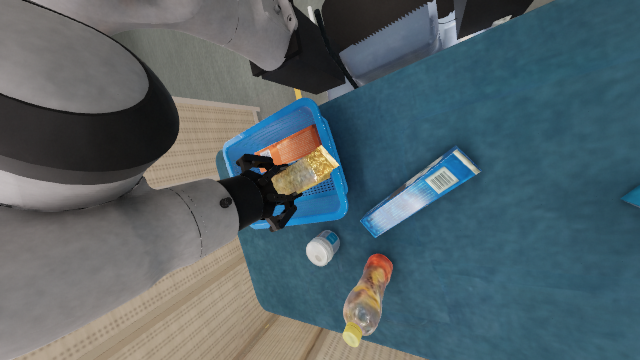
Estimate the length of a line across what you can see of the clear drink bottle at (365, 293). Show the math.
True size ~ 6.4 cm
Opposite edges: (352, 290), (382, 298)
Size in pixels = sqrt((382 - 352)**2 + (298 - 290)**2) = 31 px
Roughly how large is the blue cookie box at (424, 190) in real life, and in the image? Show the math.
True size ~ 23.9 cm
Opposite edges: (370, 232), (468, 158)
Size in pixels = sqrt((468 - 370)**2 + (232 - 158)**2) = 123 px
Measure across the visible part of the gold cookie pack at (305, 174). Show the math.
True size ~ 5.4 cm
Opposite edges: (297, 161), (312, 185)
Size in pixels = sqrt((312 - 297)**2 + (185 - 161)**2) = 28 px
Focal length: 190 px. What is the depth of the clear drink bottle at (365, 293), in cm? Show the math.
Distance = focal length * true size / size in pixels = 190 * 6.4 / 31 = 39.2 cm
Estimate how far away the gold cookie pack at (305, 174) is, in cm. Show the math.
Distance = focal length * true size / size in pixels = 190 * 5.4 / 28 = 36.6 cm
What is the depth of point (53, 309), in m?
0.117
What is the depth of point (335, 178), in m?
0.398
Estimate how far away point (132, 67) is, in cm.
11.6
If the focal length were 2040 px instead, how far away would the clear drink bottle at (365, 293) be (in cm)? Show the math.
Distance = focal length * true size / size in pixels = 2040 * 6.4 / 31 = 421.2 cm
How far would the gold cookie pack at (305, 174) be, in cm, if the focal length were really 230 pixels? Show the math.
Distance = focal length * true size / size in pixels = 230 * 5.4 / 28 = 44.4 cm
